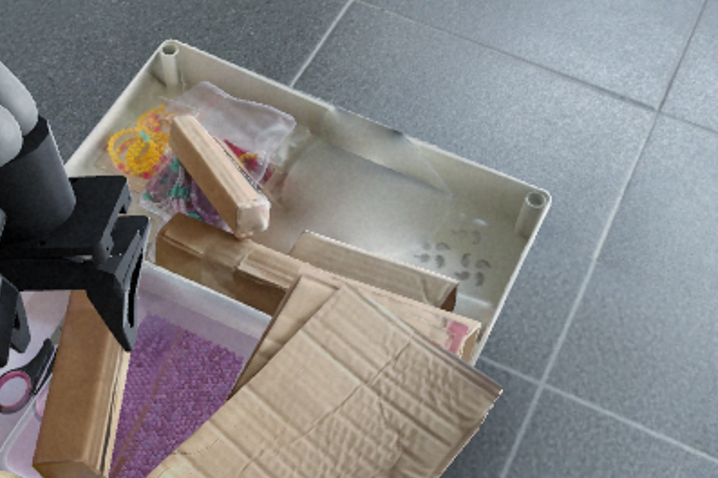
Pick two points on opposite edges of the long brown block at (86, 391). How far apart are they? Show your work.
Real span ~ 4.6 cm
Opposite edges: (48, 384), (120, 398)
Span in the image = sqrt((120 - 48)**2 + (398 - 384)**2) = 73 px
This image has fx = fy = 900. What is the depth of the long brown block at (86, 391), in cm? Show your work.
Distance = focal length * real span / span in the image = 900 * 4.6 / 73 = 56.7 cm
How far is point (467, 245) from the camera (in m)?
0.720
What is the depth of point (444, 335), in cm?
56.5
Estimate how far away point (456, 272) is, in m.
0.708
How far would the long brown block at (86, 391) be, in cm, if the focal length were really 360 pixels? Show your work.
Distance = focal length * real span / span in the image = 360 * 4.6 / 73 = 22.7 cm
